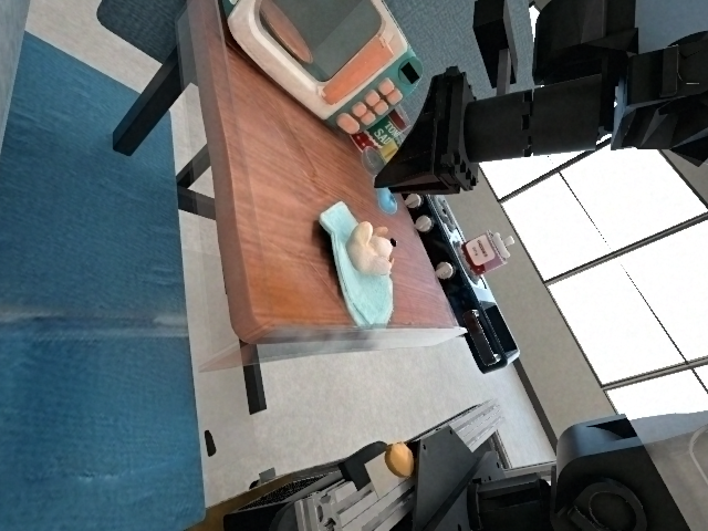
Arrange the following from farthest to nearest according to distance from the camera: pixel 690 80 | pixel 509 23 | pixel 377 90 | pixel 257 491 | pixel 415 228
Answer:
pixel 257 491, pixel 415 228, pixel 377 90, pixel 509 23, pixel 690 80

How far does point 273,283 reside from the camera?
0.711ft

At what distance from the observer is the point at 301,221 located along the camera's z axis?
0.278 meters

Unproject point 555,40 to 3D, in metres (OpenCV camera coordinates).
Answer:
(0.164, -0.184, 0.246)

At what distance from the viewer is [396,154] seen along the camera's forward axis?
33.5 cm

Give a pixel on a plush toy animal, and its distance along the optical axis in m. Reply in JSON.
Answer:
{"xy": [362, 248], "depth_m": 0.286}

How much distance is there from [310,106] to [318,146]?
0.195 feet

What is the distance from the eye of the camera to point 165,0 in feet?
1.198

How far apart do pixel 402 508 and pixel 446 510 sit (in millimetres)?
34

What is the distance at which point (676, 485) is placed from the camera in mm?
182

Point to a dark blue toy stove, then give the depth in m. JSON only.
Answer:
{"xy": [481, 316], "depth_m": 0.482}

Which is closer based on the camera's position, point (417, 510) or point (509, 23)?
point (417, 510)

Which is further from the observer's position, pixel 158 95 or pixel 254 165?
pixel 158 95

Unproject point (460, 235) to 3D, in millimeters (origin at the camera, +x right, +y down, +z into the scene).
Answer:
(226, -66, 654)

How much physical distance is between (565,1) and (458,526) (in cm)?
42.3

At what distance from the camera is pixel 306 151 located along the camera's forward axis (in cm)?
35.3

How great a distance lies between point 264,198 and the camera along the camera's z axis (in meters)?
0.253

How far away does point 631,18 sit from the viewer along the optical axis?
226mm

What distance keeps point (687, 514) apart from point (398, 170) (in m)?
0.333
